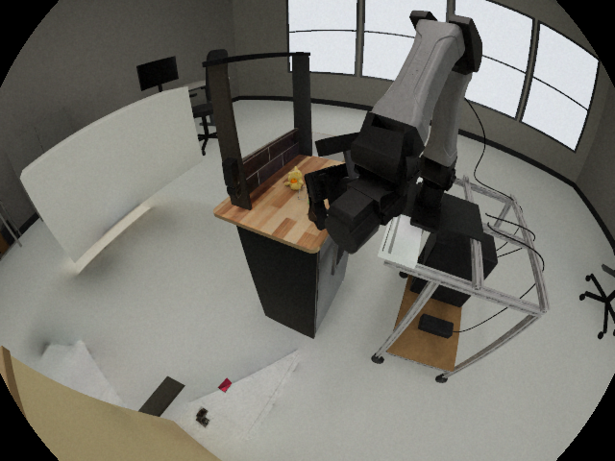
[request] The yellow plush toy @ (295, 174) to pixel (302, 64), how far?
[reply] approximately 33.8 cm
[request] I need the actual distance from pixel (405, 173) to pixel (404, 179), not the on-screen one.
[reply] approximately 0.8 cm
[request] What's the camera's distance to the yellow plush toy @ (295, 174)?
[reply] approximately 61.1 cm
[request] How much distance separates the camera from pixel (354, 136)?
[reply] approximately 33.8 cm
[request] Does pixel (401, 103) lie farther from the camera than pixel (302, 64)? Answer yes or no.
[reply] no
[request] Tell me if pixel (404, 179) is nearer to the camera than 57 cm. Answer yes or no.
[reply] yes
